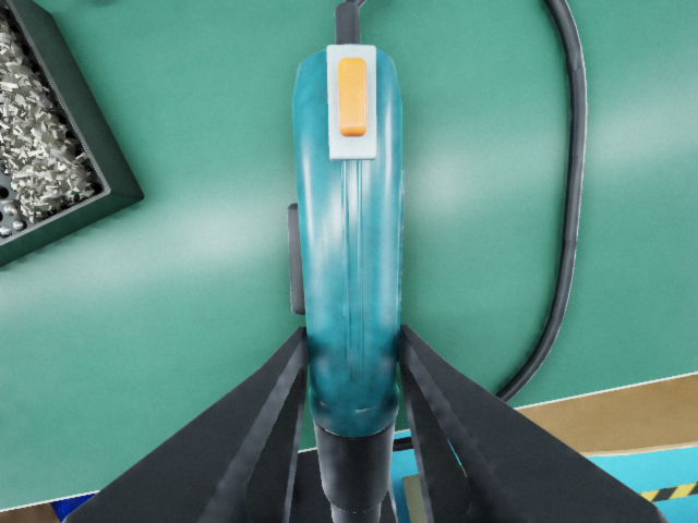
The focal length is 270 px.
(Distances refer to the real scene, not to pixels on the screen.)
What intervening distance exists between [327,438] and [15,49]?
0.183m

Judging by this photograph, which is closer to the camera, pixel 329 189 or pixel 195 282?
pixel 329 189

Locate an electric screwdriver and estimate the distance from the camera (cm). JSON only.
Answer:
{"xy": [334, 175], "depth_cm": 8.3}

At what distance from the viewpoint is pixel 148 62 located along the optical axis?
4.57 inches

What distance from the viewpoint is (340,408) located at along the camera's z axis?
0.308ft

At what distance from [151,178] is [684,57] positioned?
0.237 meters

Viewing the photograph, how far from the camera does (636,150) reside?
0.118 meters

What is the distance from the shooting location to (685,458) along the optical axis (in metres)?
0.954

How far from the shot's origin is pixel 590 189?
120mm

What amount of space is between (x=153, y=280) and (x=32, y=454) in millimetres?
113

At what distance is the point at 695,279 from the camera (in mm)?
124

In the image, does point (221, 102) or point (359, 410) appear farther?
point (221, 102)

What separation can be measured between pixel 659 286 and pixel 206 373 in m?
0.217

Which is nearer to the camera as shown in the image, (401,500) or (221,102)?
(221,102)

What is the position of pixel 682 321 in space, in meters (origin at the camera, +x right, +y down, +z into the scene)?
(0.156, 0.028, 0.126)

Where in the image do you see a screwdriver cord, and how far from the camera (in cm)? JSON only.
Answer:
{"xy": [566, 245], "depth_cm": 11.7}

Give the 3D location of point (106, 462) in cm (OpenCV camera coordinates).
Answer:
(-12.3, 10.2, 13.6)

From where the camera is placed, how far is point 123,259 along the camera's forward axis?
0.125 metres

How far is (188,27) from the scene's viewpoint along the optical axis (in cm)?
11.4

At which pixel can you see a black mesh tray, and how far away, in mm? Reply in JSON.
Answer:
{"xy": [45, 35], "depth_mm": 106}
